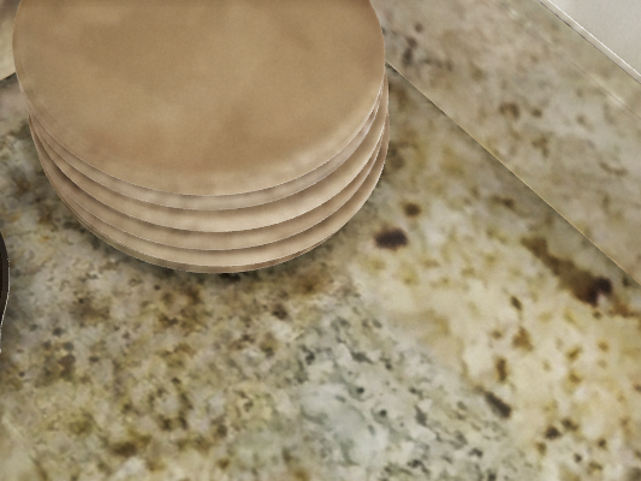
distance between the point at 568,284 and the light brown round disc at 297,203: 15.8 centimetres.
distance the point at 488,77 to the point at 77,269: 23.5 centimetres.
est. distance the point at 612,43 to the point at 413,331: 17.2 centimetres.
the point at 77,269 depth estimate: 67.3 centimetres.
